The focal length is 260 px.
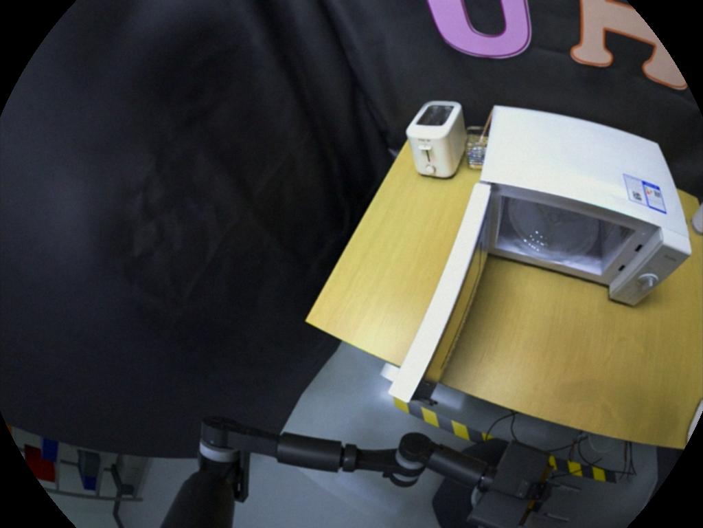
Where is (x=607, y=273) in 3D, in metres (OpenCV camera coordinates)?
(0.548, 0.021, 0.372)

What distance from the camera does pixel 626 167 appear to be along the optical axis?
27.0 centimetres

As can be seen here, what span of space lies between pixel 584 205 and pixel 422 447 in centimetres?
46.9

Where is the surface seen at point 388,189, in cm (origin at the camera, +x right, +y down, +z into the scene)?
(11.8, -24.0, 81.7)

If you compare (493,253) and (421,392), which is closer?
(421,392)

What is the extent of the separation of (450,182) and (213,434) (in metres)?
0.85

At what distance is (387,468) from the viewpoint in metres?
0.34

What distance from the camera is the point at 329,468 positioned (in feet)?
1.09

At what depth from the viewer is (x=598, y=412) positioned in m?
0.30

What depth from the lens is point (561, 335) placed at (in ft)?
1.38

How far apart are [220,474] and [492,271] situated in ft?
2.23

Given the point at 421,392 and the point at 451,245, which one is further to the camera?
the point at 451,245

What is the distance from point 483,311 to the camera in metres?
0.52

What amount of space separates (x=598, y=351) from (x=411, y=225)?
0.58 m

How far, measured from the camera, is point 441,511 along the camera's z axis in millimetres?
749

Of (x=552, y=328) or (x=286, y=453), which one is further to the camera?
(x=552, y=328)

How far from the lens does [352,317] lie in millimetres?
644

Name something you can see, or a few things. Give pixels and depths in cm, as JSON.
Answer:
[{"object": "white microwave oven", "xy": [550, 157], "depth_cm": 35.0}, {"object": "silver wire basket", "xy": [476, 164], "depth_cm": 70.5}, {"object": "white toaster", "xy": [445, 140], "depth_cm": 62.6}]
